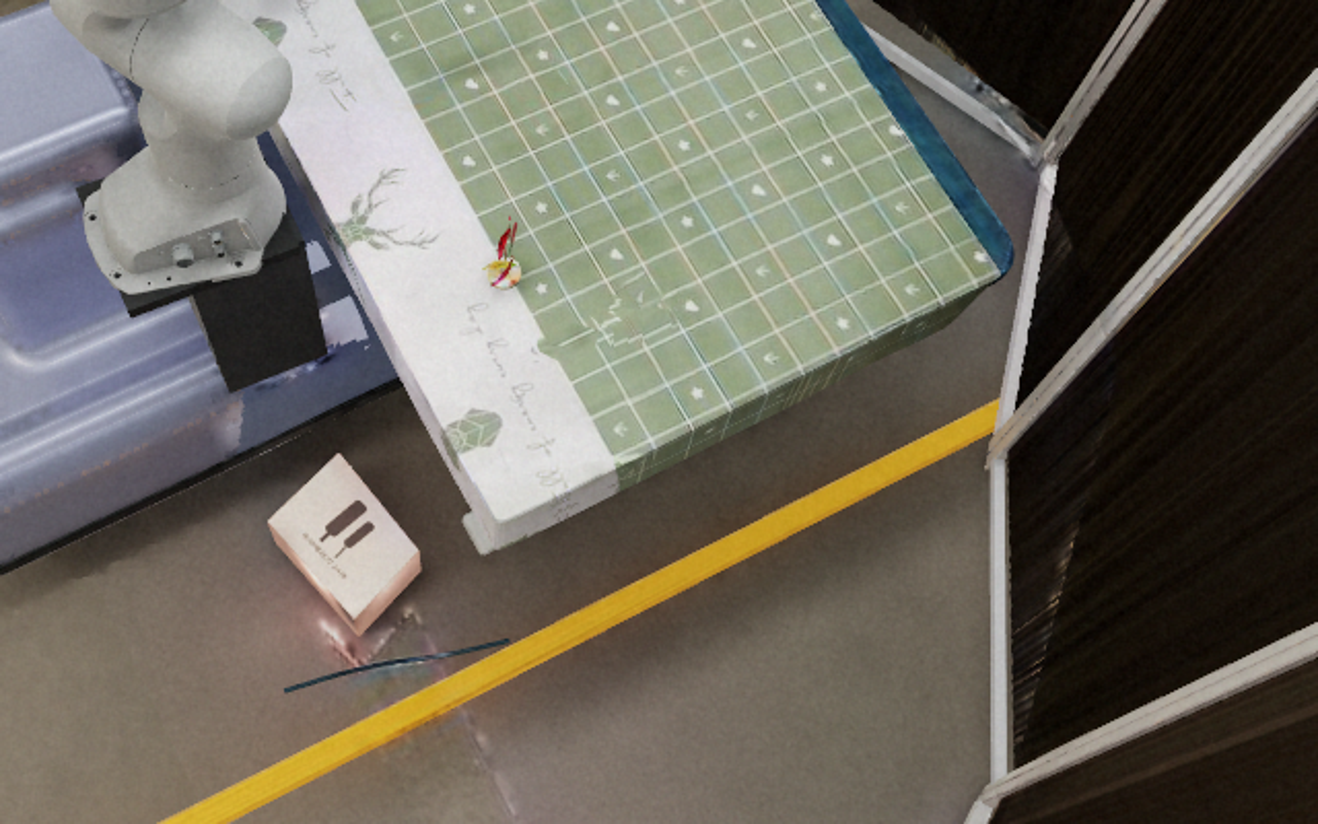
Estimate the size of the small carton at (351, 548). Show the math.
True size ≈ 21.6 cm
Endpoints: (300, 490), (395, 598)
Apparent size = √((395 − 300)² + (598 − 490)²) = 144 px
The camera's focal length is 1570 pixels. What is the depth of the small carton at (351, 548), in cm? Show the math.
Depth = focal length × true size / apparent size = 1570 × 21.6 / 144 = 235.5 cm
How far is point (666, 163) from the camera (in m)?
1.910
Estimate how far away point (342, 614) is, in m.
2.355
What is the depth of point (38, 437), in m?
2.041
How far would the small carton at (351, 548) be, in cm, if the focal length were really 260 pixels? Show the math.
Depth = focal length × true size / apparent size = 260 × 21.6 / 144 = 39.0 cm
